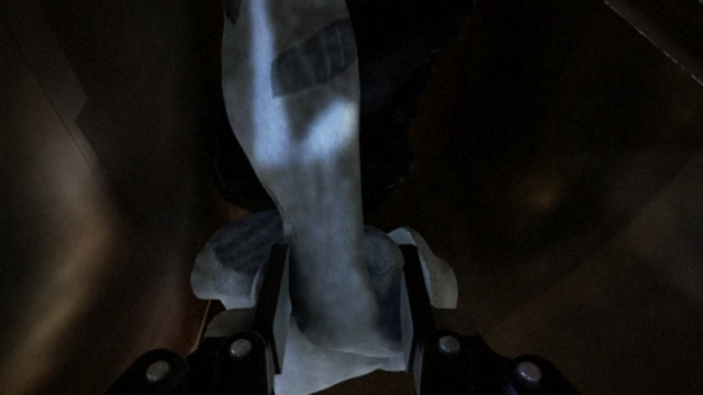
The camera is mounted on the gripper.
How far apart, point to point, are the spot at (670, 345) and the spot at (582, 123)?
(A) 10 cm (B) 19 cm
(A) 10 cm
In this photo, does the spot at (28, 49) lie less than 4 cm from the point the shot was taken from?
(A) Yes (B) No
(B) No
In terms of distance to the camera, which is greater: the spot at (495, 303) or the spot at (670, 345)?
(A) the spot at (670, 345) (B) the spot at (495, 303)
(B) the spot at (495, 303)
What's the range from the camera to the spot at (632, 334)?
(A) 9 cm (B) 15 cm (C) 27 cm (D) 5 cm
(B) 15 cm
What's the z-distance of the spot at (460, 137) from the camera?
(A) 52 cm (B) 91 cm (C) 30 cm
(C) 30 cm
Find the depth of the spot at (46, 256).
(A) 16 cm (B) 11 cm (C) 7 cm
(B) 11 cm
Tell me the distance from the viewpoint to the spot at (582, 123).
(A) 10 cm (B) 29 cm (C) 18 cm
(C) 18 cm
